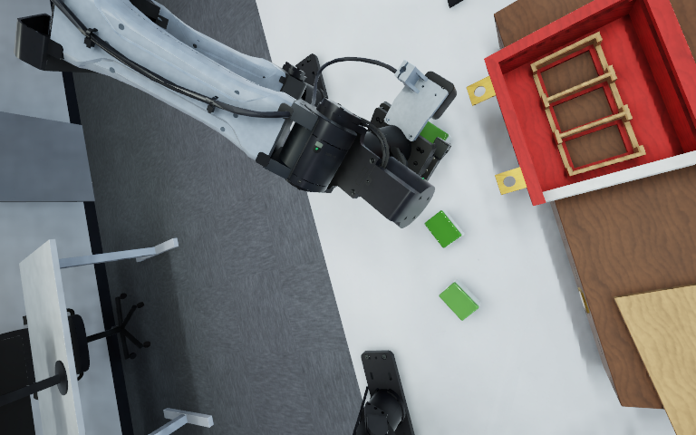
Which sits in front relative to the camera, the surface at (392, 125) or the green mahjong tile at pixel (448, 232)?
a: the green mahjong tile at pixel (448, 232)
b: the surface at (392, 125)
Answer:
b: the surface at (392, 125)
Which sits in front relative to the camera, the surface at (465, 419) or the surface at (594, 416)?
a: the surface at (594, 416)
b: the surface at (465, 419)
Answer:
a: the surface at (594, 416)
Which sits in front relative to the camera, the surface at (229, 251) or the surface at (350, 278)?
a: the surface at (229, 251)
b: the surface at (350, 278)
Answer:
b: the surface at (350, 278)
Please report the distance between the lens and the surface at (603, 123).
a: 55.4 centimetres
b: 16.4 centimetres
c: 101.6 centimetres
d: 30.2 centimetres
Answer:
d: 30.2 centimetres
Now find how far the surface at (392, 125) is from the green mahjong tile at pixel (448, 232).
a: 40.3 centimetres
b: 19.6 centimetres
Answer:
b: 19.6 centimetres
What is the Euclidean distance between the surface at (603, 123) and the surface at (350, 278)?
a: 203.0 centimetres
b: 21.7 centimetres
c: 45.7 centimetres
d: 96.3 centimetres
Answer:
c: 45.7 centimetres
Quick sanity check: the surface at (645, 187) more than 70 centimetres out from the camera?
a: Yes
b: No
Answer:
b: No
